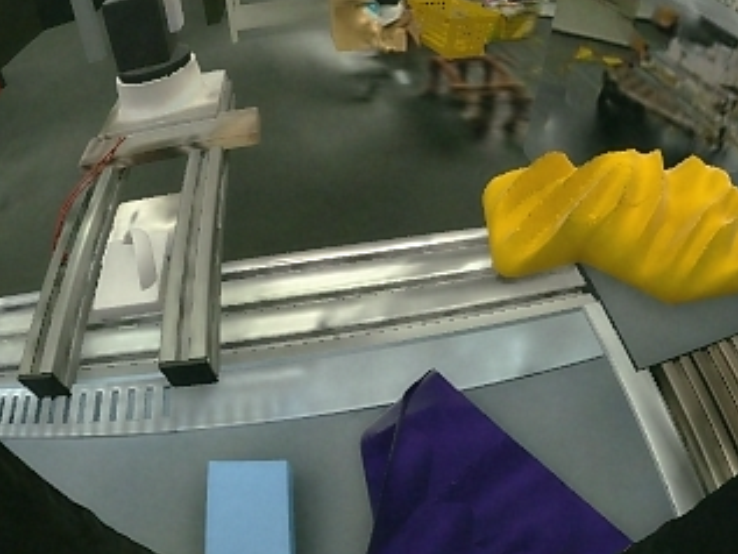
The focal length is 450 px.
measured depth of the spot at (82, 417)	233 mm
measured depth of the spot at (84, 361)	269 mm
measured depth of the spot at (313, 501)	211 mm
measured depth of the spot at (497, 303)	304 mm
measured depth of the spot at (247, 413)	237 mm
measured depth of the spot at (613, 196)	288 mm
